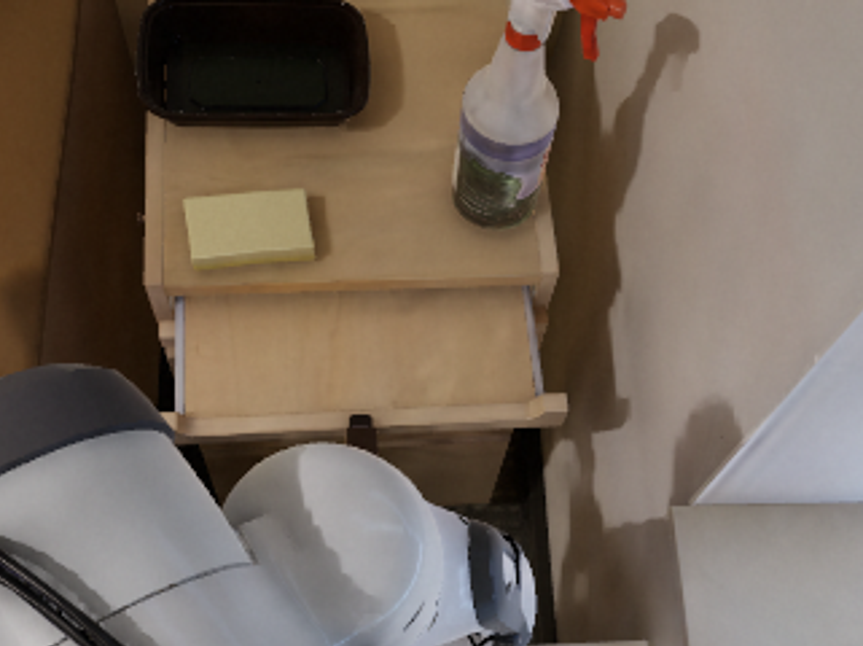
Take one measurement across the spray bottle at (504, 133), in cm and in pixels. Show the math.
True size ≈ 8.3 cm
Edges: (459, 122), (550, 144)
Apparent size = √((550 − 459)² + (144 − 122)²) = 94 px
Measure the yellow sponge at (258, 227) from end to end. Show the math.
True size ≈ 11.0 cm
Edges: (188, 234), (308, 223)
Apparent size = √((308 − 188)² + (234 − 223)²) = 121 px
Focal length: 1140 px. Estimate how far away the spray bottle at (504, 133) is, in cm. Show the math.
Distance from the camera = focal length × true size ÷ apparent size = 1140 × 8.3 ÷ 94 = 100.7 cm
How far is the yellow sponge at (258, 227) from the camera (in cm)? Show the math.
Distance from the camera = focal length × true size ÷ apparent size = 1140 × 11.0 ÷ 121 = 103.6 cm
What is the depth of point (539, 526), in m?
1.714
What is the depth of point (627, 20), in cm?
119.9
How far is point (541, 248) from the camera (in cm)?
111.6
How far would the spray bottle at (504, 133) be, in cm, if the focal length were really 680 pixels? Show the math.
Distance from the camera = focal length × true size ÷ apparent size = 680 × 8.3 ÷ 94 = 60.0 cm
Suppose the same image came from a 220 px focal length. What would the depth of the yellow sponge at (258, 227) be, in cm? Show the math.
Distance from the camera = focal length × true size ÷ apparent size = 220 × 11.0 ÷ 121 = 20.0 cm
